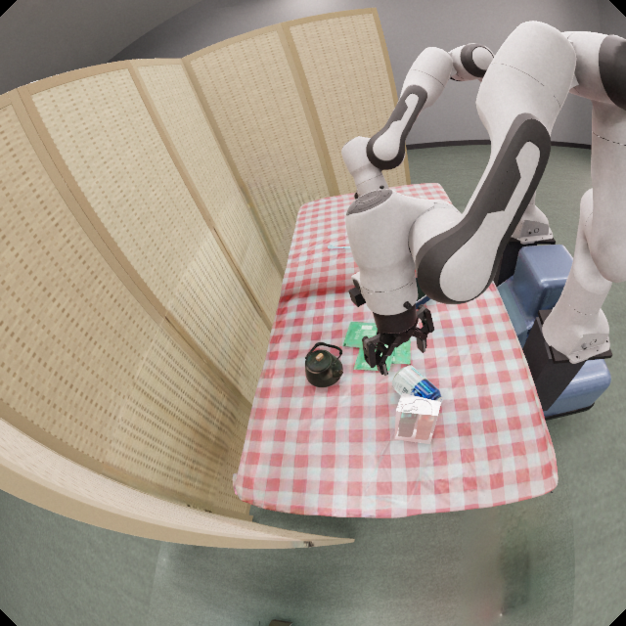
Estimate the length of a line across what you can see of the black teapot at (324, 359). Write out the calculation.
Actual span ≈ 11.5 cm
Opposite edges: (324, 342), (324, 387)
Apparent span = 387 - 342 = 45 px
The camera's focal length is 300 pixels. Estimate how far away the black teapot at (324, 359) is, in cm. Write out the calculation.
Distance from the camera = focal length · actual span / apparent span = 300 · 11.5 / 45 = 76.7 cm
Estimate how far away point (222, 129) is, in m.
1.29
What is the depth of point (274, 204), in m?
1.66
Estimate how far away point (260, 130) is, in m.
1.34
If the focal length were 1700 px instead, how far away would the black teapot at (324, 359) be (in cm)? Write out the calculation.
Distance from the camera = focal length · actual span / apparent span = 1700 · 11.5 / 45 = 434.4 cm
